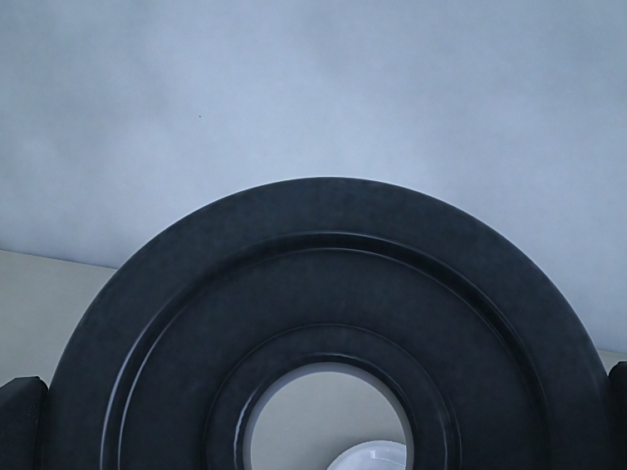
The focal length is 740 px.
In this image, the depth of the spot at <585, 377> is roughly 5 in.
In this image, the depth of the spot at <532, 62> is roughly 15 in.
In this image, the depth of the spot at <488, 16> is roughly 15 in.
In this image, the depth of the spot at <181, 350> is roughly 5 in.
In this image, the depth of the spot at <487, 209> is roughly 18 in.
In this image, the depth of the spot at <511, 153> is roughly 17 in.
